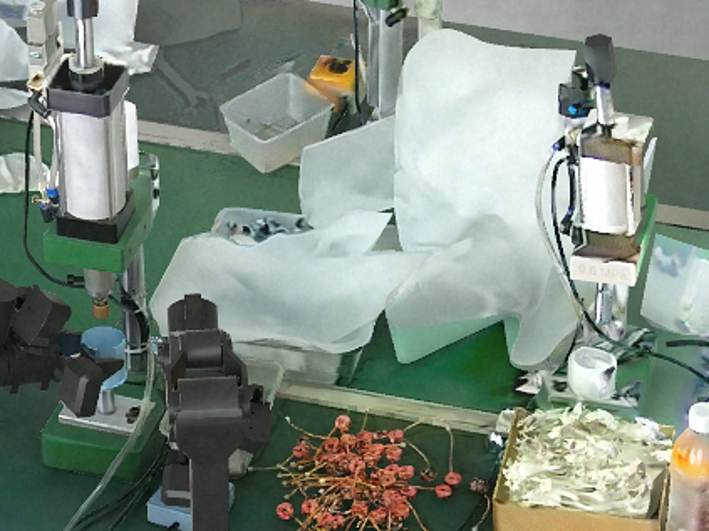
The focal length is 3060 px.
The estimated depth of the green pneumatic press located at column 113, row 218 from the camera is 3.5 metres.
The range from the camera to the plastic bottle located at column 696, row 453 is 3.4 metres.
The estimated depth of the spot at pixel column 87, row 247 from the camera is 3.5 metres.
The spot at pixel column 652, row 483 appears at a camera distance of 3.5 metres.
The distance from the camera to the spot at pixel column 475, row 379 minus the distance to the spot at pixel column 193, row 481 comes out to 0.7 metres.
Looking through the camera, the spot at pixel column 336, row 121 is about 4.3 metres away.
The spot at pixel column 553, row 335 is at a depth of 3.8 metres.
